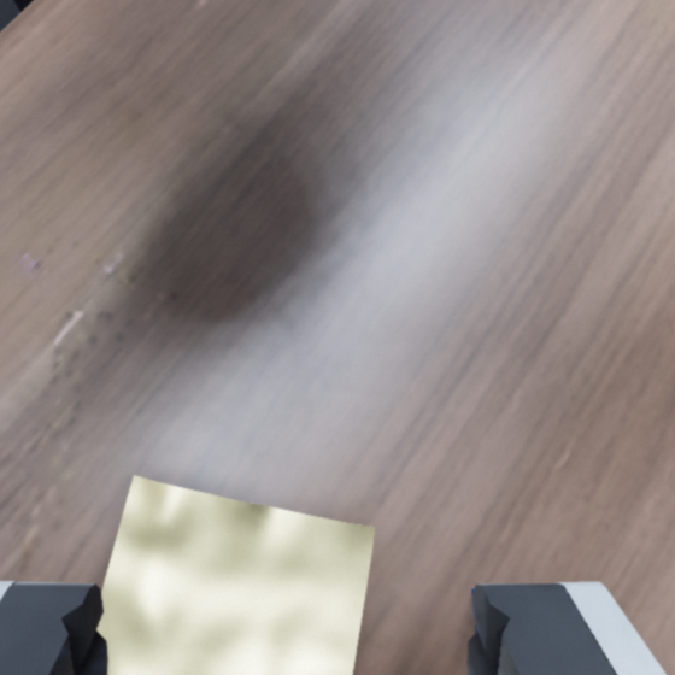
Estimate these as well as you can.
**How far should the fingers shift up or down, in the wrist frame, to be in line with pixel (x=251, y=217)?**
Offset is 3 centimeters up.

**Can you tell me the distance from the gripper's fingers to pixel (x=620, y=467)?**
I'd put it at 17 centimeters.

**State whether pixel (x=251, y=217) appears left or right of the gripper.**
I'm going with left.

**How much approach distance remains between the fingertips and pixel (x=251, y=217)?**
17 centimeters forward.

